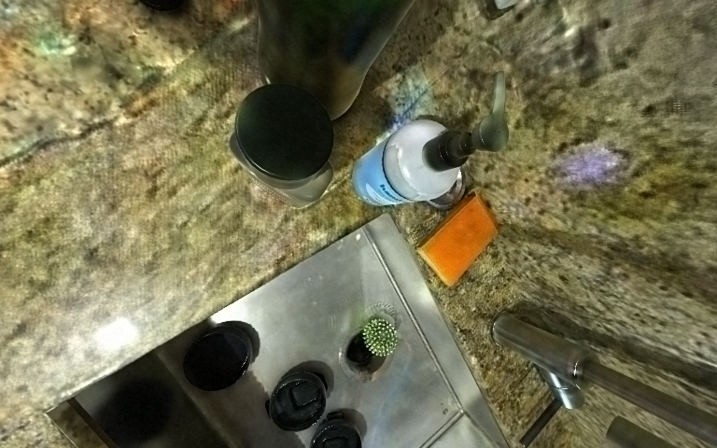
Question: Estimate the distance that separates the green spiky ball seen at [382, 329] and the black disc seen at [298, 413]. [mm] Number only.
Answer: 204

Question: Checking: how far is the black disc seen at [298, 413] from my camera right now? [mm] Number only.
Answer: 433

Question: Give the depth of the green spiky ball seen at [382, 329] relative to the camera. [mm] Number only.
Answer: 472

Question: How much distance separates the camera from the soap pump bottle seen at [397, 165]? [mm] Number only.
Answer: 192

Question: What's the depth of the water faucet spout seen at [682, 419] in this frame? [mm] Number only.
Answer: 206

Question: What's the camera depth reading for point [404, 245]? [mm] Number only.
Answer: 353

Question: Compute the depth of point [702, 369] in camera coordinates. [mm] Number only.
Answer: 229

Question: What's the depth to point [18, 89]? [mm] Number only.
Answer: 210

